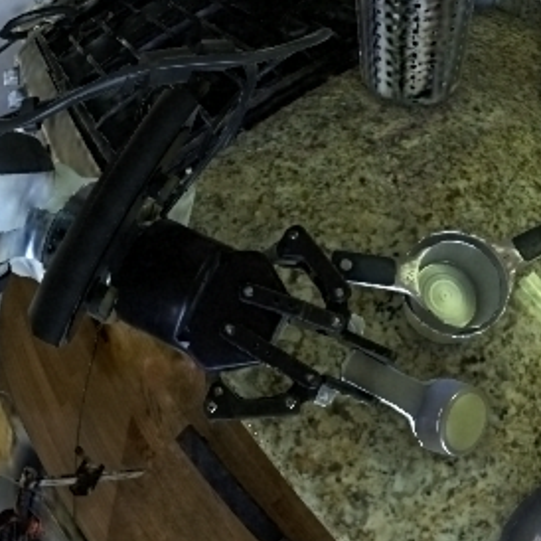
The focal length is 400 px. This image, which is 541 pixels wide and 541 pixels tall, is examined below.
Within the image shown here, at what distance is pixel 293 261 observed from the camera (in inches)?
10.30

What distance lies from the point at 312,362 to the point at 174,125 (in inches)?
8.76

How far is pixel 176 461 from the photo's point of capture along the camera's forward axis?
3.997 ft

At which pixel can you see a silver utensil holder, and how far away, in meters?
(374, 38), 0.353 meters

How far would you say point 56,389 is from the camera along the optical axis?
1.45 m

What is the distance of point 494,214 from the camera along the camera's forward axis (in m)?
0.34

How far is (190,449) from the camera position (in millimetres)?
1134

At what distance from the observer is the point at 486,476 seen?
25.5 centimetres

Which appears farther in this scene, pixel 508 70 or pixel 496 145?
pixel 508 70

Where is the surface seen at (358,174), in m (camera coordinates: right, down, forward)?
(0.085, -0.097, 0.389)

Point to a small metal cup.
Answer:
(431,417)

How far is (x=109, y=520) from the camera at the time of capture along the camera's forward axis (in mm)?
1194

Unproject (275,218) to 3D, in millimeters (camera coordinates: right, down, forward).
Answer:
(4, -51, 392)

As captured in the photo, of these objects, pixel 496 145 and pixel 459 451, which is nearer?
pixel 459 451

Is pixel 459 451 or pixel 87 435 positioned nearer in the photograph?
pixel 459 451

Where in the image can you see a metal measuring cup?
(445, 273)

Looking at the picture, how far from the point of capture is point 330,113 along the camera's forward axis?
0.43 metres

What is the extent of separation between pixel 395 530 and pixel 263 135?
413 millimetres

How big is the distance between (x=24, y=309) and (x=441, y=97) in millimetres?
1870
